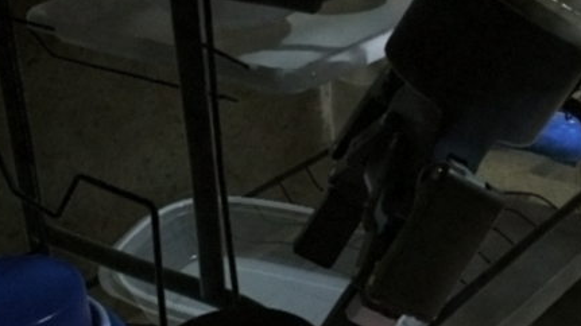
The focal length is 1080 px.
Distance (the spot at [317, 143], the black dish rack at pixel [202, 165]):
46.0 centimetres
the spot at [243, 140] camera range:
95.4 centimetres
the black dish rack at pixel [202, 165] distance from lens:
58.9 centimetres
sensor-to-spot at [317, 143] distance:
104.2 centimetres
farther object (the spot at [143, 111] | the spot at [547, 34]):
The spot at [143, 111]
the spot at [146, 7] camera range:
74.6 centimetres
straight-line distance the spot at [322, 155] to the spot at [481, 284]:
27.0 centimetres
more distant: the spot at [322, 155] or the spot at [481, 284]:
The spot at [322, 155]
